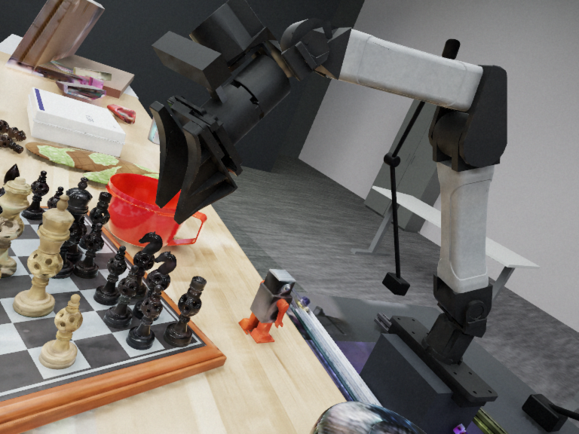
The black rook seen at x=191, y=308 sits 45 centimeters from the camera.
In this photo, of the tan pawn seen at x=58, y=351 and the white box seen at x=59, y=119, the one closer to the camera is the tan pawn.
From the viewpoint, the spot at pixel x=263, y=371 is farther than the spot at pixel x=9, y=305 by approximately 10 centimeters.
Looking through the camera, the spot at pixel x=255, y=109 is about 48 centimeters away.
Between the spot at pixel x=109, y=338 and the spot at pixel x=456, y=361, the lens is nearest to the spot at pixel x=109, y=338.
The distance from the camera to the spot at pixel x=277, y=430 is 43 centimeters.
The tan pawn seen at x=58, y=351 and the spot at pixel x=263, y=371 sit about 23 centimeters from each other.
